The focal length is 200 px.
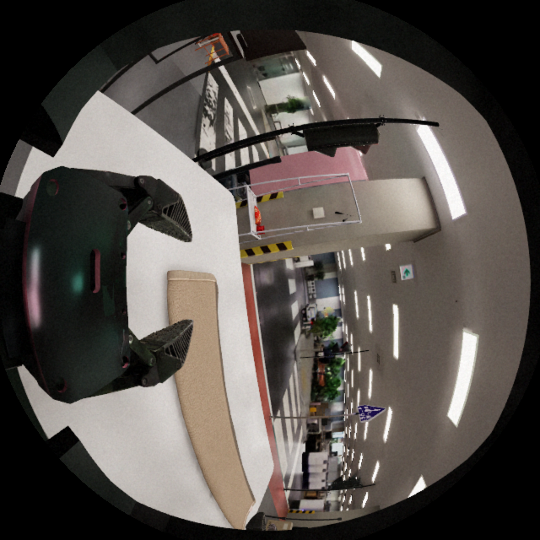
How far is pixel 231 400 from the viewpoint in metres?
0.421

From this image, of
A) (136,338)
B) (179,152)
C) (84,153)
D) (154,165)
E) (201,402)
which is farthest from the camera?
(179,152)

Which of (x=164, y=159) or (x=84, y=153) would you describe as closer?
(x=84, y=153)

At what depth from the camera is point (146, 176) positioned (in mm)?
94

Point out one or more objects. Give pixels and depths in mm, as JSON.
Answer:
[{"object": "post", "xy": [236, 170], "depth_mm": 1818}, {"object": "rack", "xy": [250, 200], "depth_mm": 1966}, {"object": "long brown strip", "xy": [196, 391], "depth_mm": 296}]

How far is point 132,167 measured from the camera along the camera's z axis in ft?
0.742

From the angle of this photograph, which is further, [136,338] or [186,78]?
[186,78]

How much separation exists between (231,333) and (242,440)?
1.115 ft

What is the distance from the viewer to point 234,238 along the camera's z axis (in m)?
0.609

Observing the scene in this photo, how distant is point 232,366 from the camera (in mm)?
466

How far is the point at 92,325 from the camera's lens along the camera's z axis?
48 mm

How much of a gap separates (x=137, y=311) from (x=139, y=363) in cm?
17.4

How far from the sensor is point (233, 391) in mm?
441

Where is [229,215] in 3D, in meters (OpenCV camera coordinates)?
(-0.128, -0.170, 0.583)

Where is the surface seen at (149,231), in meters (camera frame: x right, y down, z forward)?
(-0.194, -0.062, 0.270)

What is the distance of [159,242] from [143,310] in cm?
11.7

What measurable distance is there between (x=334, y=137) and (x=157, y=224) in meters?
1.831

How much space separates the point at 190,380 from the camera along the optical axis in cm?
28.9
